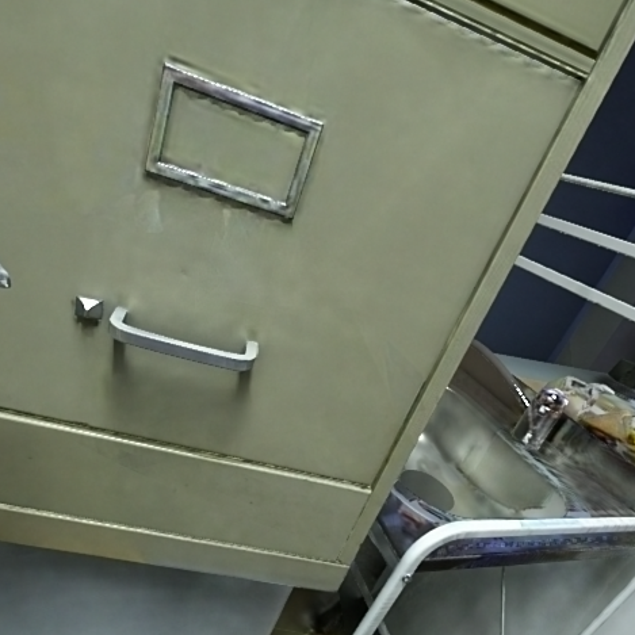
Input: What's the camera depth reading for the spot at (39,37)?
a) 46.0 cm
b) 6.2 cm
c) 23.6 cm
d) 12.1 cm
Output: c
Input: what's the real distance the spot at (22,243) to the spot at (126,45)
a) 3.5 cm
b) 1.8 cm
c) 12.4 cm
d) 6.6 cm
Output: c
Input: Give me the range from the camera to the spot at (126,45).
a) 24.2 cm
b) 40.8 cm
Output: a
